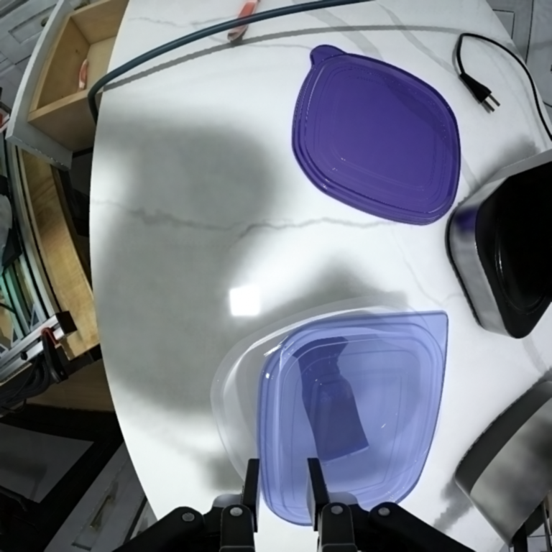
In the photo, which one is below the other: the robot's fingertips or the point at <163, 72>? The robot's fingertips appear below the point at <163, 72> in the photo.
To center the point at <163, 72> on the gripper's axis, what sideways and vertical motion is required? The alignment correction needed for the point at <163, 72> in the tool frame is 114 millimeters left and 304 millimeters up.
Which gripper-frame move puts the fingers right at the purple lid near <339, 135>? It needs 50 millimeters right, 225 millimeters up and 89 millimeters forward.
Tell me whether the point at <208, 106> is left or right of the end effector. Left, judging by the image.
